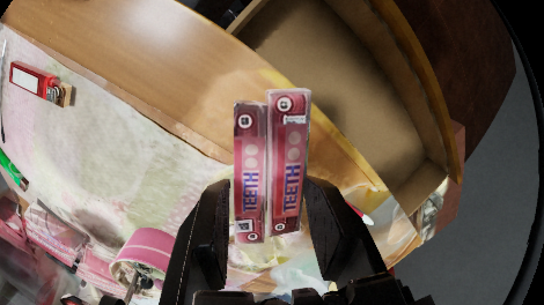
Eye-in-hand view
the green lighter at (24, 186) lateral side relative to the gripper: Left.
